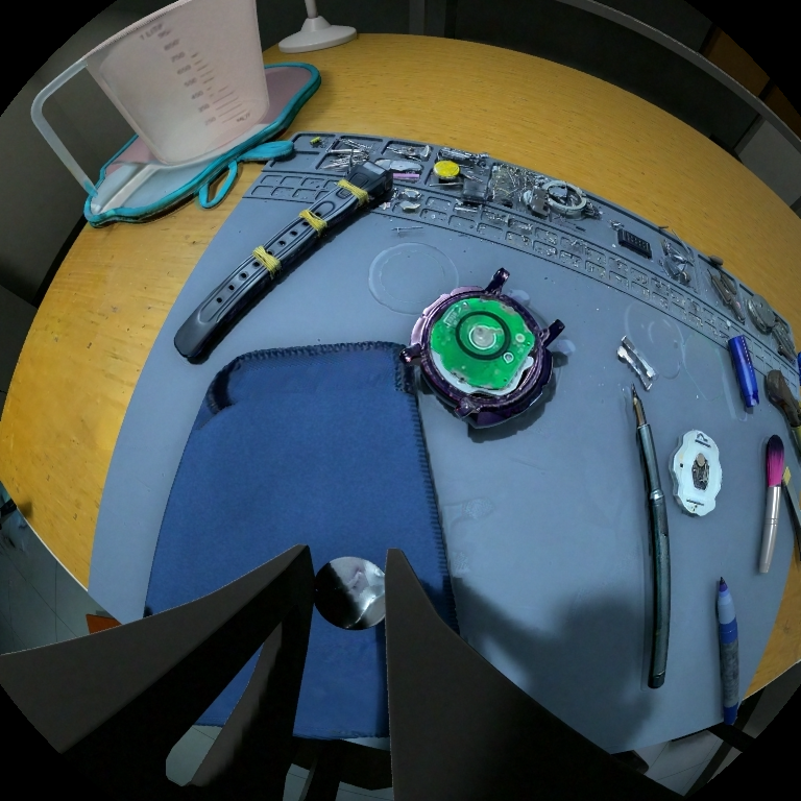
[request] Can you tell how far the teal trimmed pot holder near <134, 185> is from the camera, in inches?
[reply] 6.6
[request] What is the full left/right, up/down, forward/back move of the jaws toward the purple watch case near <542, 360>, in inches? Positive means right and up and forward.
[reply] [+2.6, +1.7, +2.2]
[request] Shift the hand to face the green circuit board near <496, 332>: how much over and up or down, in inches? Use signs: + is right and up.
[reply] [+1.9, +2.0]
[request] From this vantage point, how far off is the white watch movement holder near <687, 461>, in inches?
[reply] 4.6
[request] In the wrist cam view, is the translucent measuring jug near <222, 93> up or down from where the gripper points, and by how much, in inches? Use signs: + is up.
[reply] +8.3
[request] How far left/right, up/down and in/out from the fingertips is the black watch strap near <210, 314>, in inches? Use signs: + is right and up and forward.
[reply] [-2.9, +2.4, +3.1]
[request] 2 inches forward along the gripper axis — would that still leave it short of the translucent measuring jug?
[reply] yes
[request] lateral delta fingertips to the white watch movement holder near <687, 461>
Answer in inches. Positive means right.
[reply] +5.8
